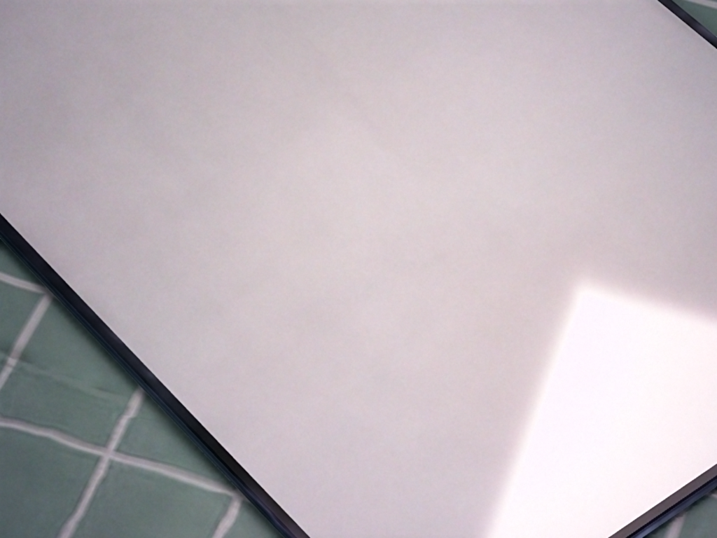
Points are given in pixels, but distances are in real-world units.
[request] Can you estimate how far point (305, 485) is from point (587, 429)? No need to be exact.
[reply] About 8 cm, straight-line.
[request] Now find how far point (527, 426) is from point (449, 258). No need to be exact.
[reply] Estimated: 6 cm.
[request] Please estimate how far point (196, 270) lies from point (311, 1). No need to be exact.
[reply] It's about 12 cm.
